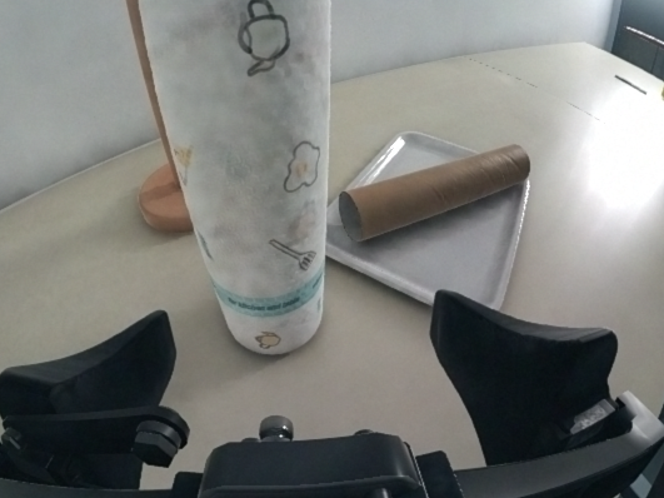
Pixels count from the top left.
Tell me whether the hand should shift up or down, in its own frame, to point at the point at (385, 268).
Down

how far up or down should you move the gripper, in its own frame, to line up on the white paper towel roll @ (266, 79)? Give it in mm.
89 millimeters up

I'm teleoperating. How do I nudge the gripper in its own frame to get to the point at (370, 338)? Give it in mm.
61 millimeters right, 86 millimeters down, 118 millimeters forward

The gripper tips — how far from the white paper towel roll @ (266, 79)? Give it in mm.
91 millimeters

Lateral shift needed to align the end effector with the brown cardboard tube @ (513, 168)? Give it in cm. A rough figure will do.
26 centimeters right

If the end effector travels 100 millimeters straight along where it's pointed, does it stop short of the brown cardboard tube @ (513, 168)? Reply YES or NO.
YES

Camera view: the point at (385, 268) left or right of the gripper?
Right

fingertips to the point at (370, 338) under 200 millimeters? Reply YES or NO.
YES

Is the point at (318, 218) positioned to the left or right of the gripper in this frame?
Right

